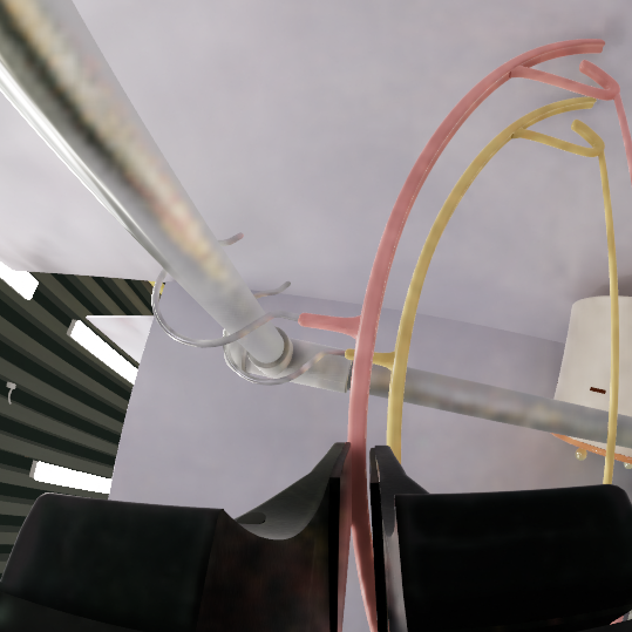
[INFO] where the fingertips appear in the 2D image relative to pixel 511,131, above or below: below
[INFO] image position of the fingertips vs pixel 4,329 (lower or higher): lower
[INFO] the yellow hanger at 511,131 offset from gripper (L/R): 88 millimeters to the right
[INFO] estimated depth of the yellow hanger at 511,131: 224 millimeters
